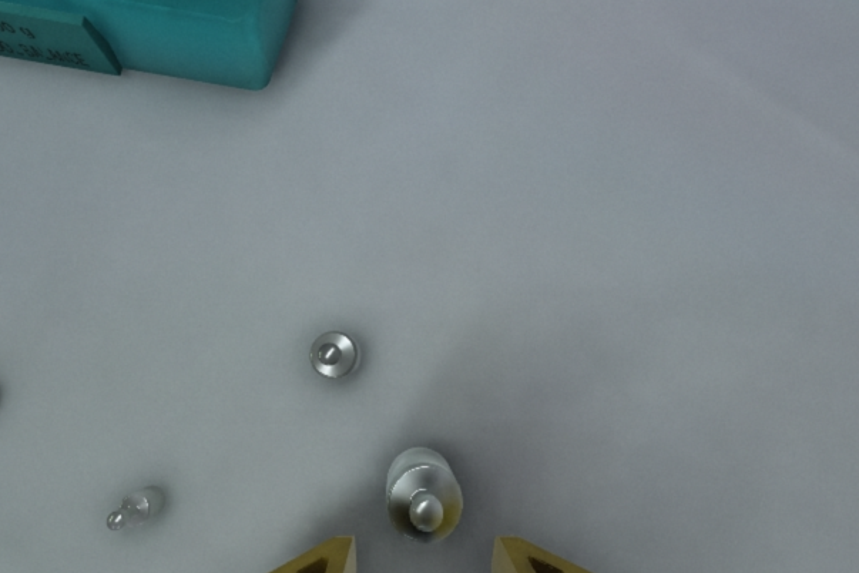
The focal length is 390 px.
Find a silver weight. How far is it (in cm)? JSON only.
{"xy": [426, 499], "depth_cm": 9.2}
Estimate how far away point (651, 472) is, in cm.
11.9
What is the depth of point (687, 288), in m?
0.127
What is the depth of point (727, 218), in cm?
13.1
